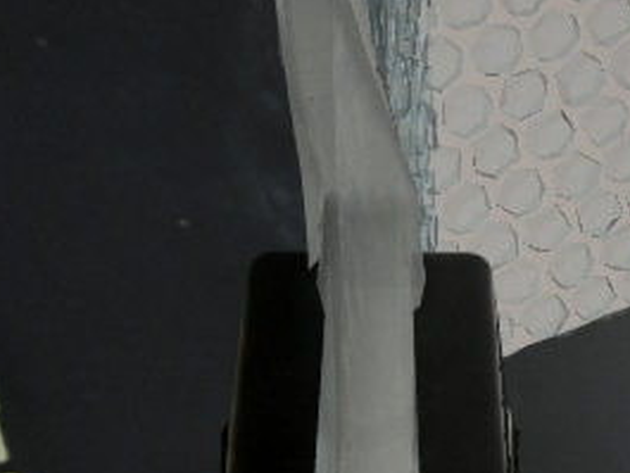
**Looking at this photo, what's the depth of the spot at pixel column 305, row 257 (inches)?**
5.7 in from the camera.

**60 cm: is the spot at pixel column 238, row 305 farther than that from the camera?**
no

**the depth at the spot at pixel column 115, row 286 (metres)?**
0.396 m, roughly.

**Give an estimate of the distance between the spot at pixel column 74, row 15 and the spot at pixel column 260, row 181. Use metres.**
approx 0.055 m

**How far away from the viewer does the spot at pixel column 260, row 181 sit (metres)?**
The depth is 0.377 m.

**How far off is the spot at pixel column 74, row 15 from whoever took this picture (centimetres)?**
I'd estimate 35.3 cm.

